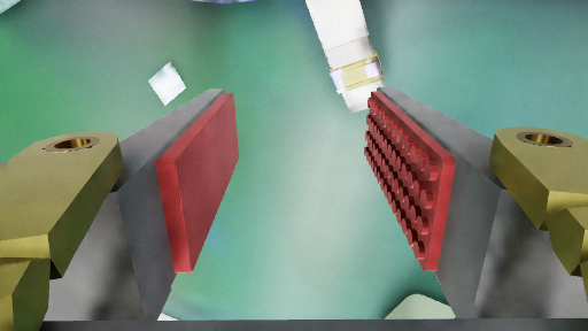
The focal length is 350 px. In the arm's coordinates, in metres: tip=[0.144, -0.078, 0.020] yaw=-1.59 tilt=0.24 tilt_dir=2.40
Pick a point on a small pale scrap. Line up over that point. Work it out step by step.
Small pale scrap: pixel (167, 81)
Where the gripper would land: (321, 62)
Gap right in the picture ~ -0.078 m
Gap up in the picture ~ -0.011 m
Picture right, in the arm's axes = (cos(yaw), sin(yaw)) = (cos(-1.59), sin(-1.59)) = (-0.019, -1.000)
Picture up, in the arm's axes = (-sin(yaw), cos(yaw)) = (1.000, -0.019)
Move = gap right * picture right + gap up * picture up = -0.078 * (-0.019, -1.000) + (-0.011) * (1.000, -0.019) = (-0.010, 0.078) m
Target = tip + move = (0.144, -0.078) + (-0.010, 0.078) = (0.134, 0.000) m
Distance to move = sqrt((-0.010)**2 + 0.078**2) = 0.079 m
Lined up before the move (within 0.02 m)? 0.079 >= 0.02, so no
